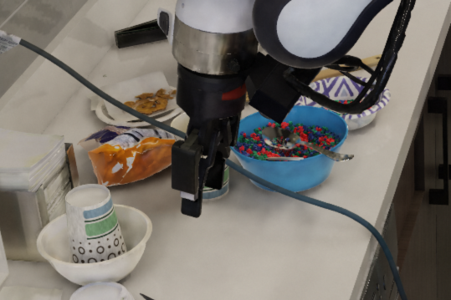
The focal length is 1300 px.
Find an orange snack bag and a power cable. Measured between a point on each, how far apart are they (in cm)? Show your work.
Orange snack bag: at (138, 159), depth: about 192.8 cm
Power cable: at (291, 194), depth: about 176.1 cm
Difference across the image: about 22.2 cm
Depth difference = 192.8 - 176.1 = 16.7 cm
Distance = sqrt(difference across the image^2 + depth difference^2) = sqrt(22.2^2 + 16.7^2) = 27.8 cm
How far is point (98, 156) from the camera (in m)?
1.92
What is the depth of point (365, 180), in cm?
188.5
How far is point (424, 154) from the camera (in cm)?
228.7
